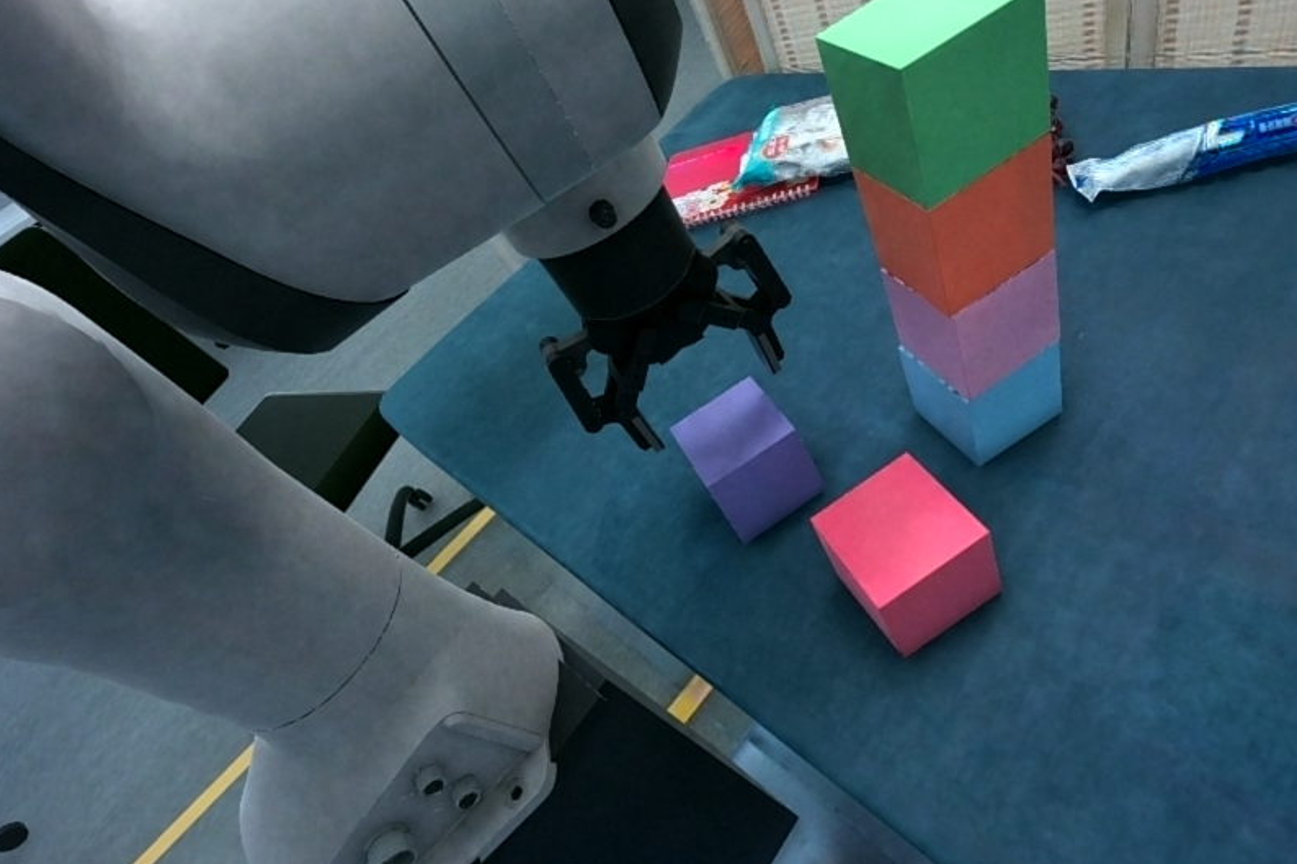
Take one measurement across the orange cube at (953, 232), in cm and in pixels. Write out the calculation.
True size ~ 9.5 cm
Opposite edges: (875, 246), (1053, 215)
Apparent size = sqrt((1053 - 875)**2 + (246 - 215)**2) = 181 px
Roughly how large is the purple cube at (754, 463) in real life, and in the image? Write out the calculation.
True size ~ 9.8 cm
Opposite edges: (712, 400), (788, 514)
Apparent size = sqrt((788 - 712)**2 + (514 - 400)**2) = 137 px
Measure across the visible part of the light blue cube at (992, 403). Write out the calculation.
True size ~ 9.8 cm
Opposite edges: (914, 407), (1061, 401)
Apparent size = sqrt((1061 - 914)**2 + (407 - 401)**2) = 147 px
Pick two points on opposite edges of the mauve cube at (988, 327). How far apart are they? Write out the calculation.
True size ~ 9.6 cm
Opposite edges: (898, 337), (1058, 320)
Apparent size = sqrt((1058 - 898)**2 + (337 - 320)**2) = 161 px
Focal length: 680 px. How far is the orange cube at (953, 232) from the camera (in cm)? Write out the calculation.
Distance = focal length * true size / apparent size = 680 * 9.5 / 181 = 35.7 cm
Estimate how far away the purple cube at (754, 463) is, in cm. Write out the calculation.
Distance = focal length * true size / apparent size = 680 * 9.8 / 137 = 48.6 cm
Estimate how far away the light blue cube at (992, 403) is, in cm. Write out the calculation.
Distance = focal length * true size / apparent size = 680 * 9.8 / 147 = 45.3 cm
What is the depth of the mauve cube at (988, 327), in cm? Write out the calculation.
Distance = focal length * true size / apparent size = 680 * 9.6 / 161 = 40.5 cm
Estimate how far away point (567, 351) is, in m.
0.380
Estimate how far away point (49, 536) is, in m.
0.194
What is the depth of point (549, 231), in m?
0.305
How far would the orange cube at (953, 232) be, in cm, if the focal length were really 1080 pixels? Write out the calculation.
Distance = focal length * true size / apparent size = 1080 * 9.5 / 181 = 56.7 cm
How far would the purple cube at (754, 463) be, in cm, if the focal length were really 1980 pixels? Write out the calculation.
Distance = focal length * true size / apparent size = 1980 * 9.8 / 137 = 141.6 cm
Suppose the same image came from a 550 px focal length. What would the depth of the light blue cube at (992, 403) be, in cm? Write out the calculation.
Distance = focal length * true size / apparent size = 550 * 9.8 / 147 = 36.7 cm
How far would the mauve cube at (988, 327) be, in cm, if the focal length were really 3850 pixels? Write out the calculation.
Distance = focal length * true size / apparent size = 3850 * 9.6 / 161 = 229.6 cm
